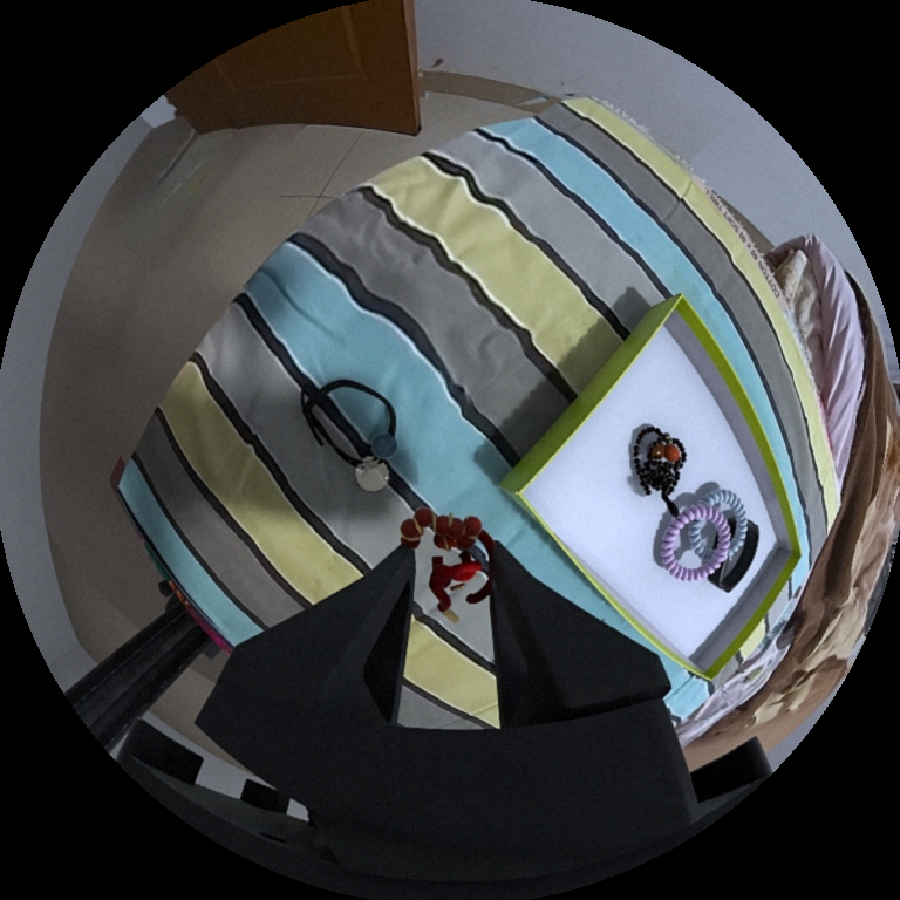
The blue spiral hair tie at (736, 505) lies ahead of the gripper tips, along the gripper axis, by 45 mm.
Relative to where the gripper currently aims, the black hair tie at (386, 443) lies 33 mm to the left and 22 mm up.
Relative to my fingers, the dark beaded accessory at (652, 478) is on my right.
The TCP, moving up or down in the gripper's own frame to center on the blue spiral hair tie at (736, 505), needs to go 18 mm down.
